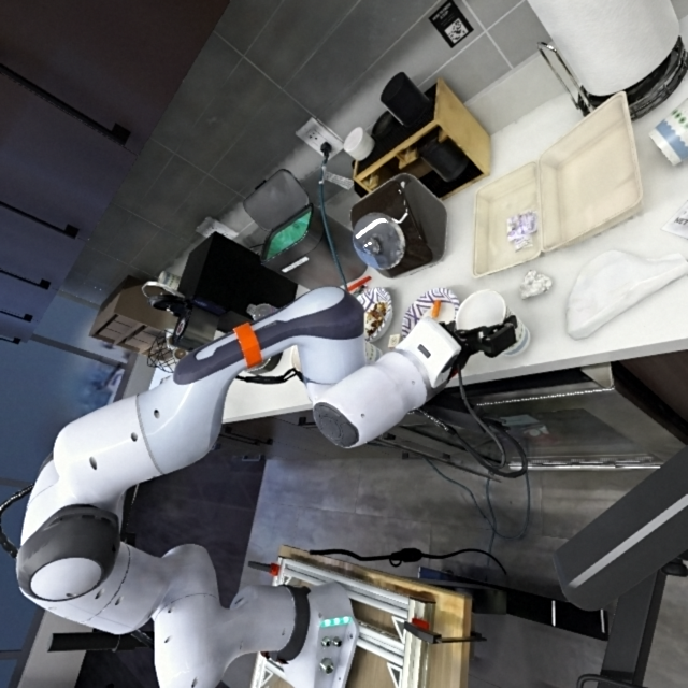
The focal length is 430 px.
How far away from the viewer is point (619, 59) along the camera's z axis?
67.9cm

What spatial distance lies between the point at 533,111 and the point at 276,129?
24.22 inches

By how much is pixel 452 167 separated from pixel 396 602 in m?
0.946

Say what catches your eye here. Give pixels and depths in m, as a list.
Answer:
- gray container [278, 205]: 1.180 m
- beige takeout container [570, 212]: 0.770 m
- white sheet [626, 273]: 0.634 m
- paper towel roll [602, 59]: 0.685 m

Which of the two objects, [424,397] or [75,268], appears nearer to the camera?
[424,397]

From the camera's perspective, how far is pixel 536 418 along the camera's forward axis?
878 millimetres

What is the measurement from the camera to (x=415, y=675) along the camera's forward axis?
75.5cm

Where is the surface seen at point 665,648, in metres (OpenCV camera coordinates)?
(0.824, 0.780, 1.094)

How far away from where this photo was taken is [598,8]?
0.619 metres

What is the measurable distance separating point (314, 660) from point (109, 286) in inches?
75.16

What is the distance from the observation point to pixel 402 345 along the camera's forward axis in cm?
58.5

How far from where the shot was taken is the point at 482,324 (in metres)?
0.752

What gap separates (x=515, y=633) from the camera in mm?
1363

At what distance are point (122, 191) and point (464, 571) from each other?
1.788 m

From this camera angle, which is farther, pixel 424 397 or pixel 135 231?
pixel 135 231

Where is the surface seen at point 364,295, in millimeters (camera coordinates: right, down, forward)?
(54, -126, 1098)

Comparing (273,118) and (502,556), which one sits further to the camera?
(502,556)

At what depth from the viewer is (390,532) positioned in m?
1.868
